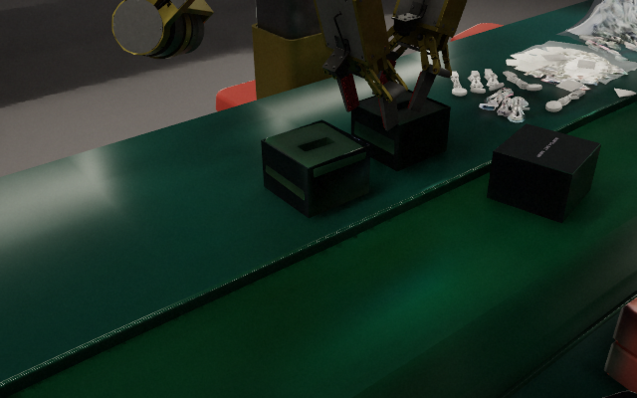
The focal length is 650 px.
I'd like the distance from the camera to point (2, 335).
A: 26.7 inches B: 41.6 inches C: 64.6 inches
A
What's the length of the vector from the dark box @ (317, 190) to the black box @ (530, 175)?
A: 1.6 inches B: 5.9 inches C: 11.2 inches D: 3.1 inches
C
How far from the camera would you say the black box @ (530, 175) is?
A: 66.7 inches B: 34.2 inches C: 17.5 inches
B
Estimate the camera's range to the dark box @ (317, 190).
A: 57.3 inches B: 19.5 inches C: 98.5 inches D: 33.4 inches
D
